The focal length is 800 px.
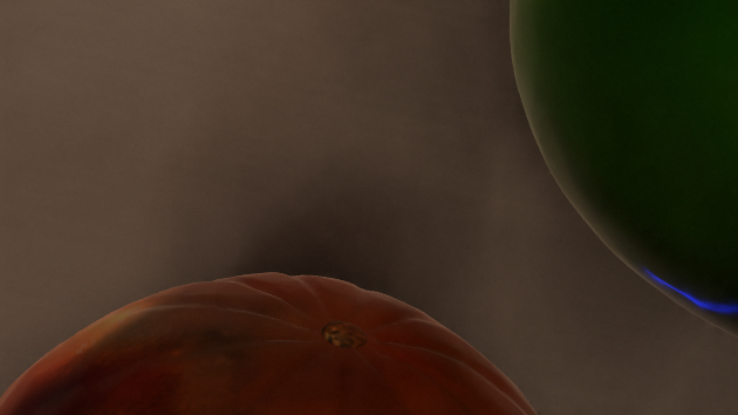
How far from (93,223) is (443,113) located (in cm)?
5.9

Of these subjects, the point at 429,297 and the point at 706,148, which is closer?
the point at 706,148

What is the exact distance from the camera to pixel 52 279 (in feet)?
0.427

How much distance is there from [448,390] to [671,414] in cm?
8.0

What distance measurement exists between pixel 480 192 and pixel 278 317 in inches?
2.35

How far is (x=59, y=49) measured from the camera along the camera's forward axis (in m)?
0.123

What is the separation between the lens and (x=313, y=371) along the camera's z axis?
7.3 cm

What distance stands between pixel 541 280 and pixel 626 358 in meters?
0.021

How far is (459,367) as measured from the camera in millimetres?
82

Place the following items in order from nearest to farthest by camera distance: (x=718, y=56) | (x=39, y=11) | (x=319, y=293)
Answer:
(x=718, y=56) < (x=319, y=293) < (x=39, y=11)

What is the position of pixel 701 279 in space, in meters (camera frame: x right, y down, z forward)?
(0.031, 0.007, 0.074)

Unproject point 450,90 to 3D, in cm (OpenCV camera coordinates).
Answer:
(1.3, -1.9, 12.8)

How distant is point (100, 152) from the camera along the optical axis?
127 mm

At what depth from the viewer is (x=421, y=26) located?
0.126 m

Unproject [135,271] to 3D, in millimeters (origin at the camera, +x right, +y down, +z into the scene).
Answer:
(-38, 10, 131)

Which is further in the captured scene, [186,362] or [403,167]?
[403,167]

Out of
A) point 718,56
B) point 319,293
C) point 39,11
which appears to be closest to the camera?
point 718,56

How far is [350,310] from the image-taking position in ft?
0.279

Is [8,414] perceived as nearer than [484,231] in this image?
Yes

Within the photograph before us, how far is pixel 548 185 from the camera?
0.132 metres

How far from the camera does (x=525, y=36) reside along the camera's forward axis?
0.083 meters

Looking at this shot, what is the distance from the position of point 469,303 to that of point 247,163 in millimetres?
43

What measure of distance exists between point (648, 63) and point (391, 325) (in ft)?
0.121
